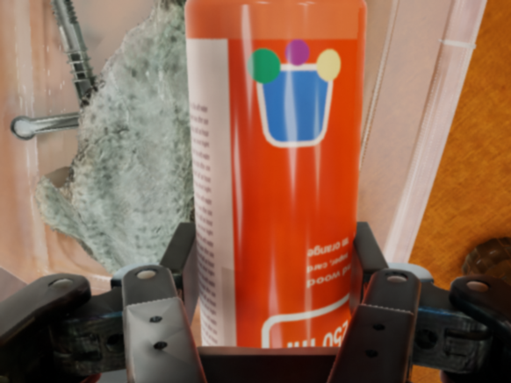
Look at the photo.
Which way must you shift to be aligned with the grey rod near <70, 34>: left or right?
left
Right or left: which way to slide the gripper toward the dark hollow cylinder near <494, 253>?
right
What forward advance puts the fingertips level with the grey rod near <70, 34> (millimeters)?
185
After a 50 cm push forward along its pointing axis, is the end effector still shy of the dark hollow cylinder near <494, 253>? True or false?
false
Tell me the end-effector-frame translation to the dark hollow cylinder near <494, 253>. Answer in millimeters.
right: 165, down: 96 and forward: 208
